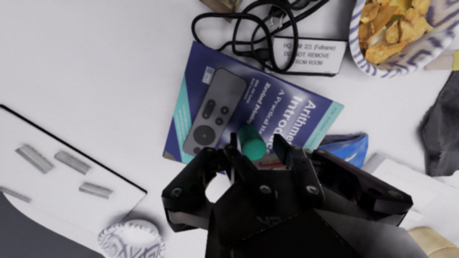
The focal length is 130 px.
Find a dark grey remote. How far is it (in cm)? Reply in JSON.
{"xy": [228, 88], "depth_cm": 18.0}
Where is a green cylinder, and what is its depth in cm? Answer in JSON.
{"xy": [253, 141], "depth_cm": 15.6}
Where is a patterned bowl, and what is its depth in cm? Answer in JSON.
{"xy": [440, 20], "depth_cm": 18.4}
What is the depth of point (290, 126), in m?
0.21
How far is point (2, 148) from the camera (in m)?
0.25
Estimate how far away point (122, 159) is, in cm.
27.5
